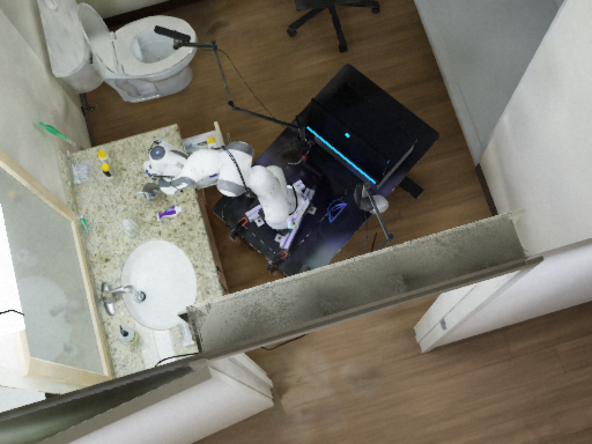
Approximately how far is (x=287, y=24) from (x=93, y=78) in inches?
51.10

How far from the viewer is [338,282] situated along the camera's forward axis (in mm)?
2016

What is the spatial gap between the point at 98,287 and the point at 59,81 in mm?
1265

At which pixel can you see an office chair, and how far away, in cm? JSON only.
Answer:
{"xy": [325, 4], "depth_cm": 435.8}

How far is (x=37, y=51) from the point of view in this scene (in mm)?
3916

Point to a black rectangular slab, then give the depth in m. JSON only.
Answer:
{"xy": [342, 130], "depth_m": 3.558}

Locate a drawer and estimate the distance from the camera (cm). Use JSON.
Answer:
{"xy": [217, 137], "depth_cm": 385.4}

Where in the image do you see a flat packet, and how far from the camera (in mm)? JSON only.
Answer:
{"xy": [88, 168], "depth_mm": 3756}

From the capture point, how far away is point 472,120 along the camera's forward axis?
4589mm

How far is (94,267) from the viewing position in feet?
11.94

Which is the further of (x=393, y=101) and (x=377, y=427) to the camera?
(x=377, y=427)

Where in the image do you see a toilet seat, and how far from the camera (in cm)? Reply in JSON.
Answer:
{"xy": [127, 34], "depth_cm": 439.2}

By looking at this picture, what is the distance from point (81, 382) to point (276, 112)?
7.345 ft

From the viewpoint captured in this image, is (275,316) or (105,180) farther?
(105,180)

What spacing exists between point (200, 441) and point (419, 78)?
242.7 centimetres

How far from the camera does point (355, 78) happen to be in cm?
395.3

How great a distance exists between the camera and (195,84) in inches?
187.26

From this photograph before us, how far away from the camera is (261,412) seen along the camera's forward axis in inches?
167.38

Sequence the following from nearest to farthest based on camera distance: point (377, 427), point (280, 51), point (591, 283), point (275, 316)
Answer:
point (275, 316), point (591, 283), point (377, 427), point (280, 51)

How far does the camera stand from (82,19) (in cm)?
400.8

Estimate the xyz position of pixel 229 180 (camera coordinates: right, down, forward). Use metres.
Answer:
(-0.256, -0.158, 3.049)

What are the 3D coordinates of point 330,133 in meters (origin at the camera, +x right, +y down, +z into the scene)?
(0.158, -0.410, 3.668)

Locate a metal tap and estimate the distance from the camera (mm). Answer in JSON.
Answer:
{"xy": [131, 289], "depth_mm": 3528}
